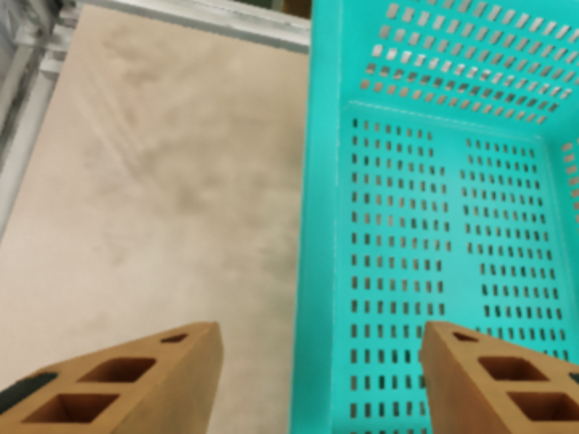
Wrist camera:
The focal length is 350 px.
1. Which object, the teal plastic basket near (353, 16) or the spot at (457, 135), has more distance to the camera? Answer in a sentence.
The spot at (457, 135) is further.
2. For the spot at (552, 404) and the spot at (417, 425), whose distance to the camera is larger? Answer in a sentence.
I think the spot at (417, 425).
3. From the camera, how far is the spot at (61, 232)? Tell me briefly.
Around 8.9 inches.
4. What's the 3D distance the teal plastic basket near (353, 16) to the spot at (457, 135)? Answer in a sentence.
That's roughly 5.2 inches.
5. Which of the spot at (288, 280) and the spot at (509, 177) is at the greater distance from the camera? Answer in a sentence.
The more distant is the spot at (509, 177).
